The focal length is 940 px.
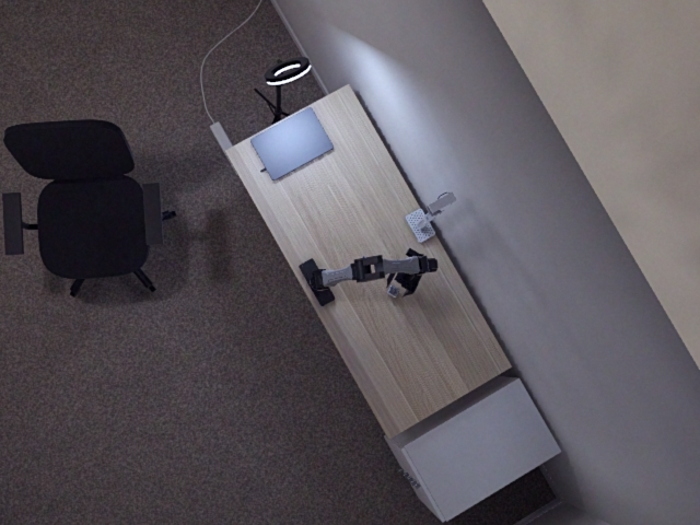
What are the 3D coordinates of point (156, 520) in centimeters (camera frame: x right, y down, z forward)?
(-92.9, 123.9, 453.3)

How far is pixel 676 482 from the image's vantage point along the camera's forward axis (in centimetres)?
288.9

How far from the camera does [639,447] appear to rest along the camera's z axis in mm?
3052

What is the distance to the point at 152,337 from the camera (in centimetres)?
461.6

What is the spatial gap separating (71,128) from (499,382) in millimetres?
2115

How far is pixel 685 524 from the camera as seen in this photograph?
3.02m

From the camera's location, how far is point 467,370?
3.98 metres

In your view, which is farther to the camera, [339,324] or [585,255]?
[339,324]

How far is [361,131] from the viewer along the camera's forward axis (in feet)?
13.29

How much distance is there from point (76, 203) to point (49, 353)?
0.84 metres

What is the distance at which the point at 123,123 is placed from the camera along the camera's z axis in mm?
4709

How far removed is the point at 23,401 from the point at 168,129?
150.6 centimetres

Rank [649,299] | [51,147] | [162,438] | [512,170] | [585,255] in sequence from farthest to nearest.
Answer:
[162,438]
[51,147]
[512,170]
[585,255]
[649,299]

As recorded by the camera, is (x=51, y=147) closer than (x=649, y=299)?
No

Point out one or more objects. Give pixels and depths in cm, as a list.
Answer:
- laptop (284, 143): 400.3 cm

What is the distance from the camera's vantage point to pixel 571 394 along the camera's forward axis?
136.77 inches

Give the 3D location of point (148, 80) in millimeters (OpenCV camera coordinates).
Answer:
(-1015, -916, 4740)

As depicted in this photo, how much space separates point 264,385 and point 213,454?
0.41 meters
